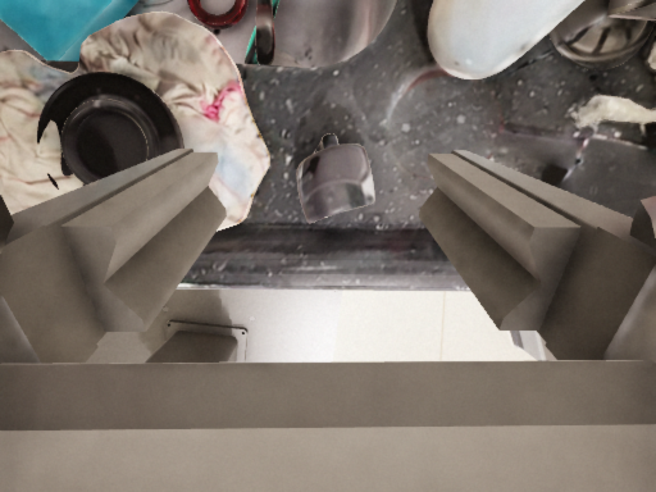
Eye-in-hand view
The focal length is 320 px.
the red plastic ring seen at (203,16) left or right of hand: Left
tool-frame up/down offset to the small white rag strip seen at (622,113): Up 0.5 inches
the red plastic ring vertical alignment error from the tool axis, hand camera: Up 3.3 inches
closer object to fingertips the point at (63,124) vs the point at (531,31): The point at (531,31)
the point at (214,188) along-axis offset from the jaw tips: 3.0 inches
camera range to the small white rag strip seen at (622,113): 7.6 inches
the small white rag strip seen at (622,113) horizontal side vs hand: Right
